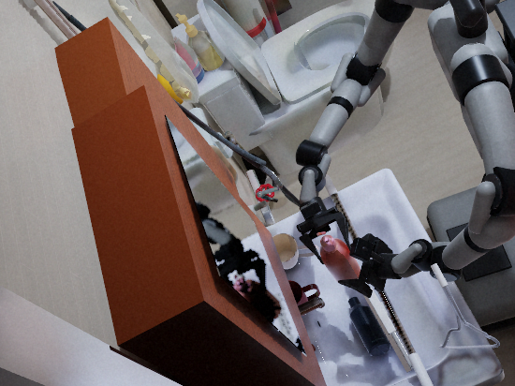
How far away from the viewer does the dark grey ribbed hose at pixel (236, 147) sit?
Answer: 1.66 m
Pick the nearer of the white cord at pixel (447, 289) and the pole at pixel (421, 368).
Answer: the white cord
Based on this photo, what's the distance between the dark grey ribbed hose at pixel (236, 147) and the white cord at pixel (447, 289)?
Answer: 0.68 m
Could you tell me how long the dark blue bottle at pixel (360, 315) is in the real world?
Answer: 0.14 m
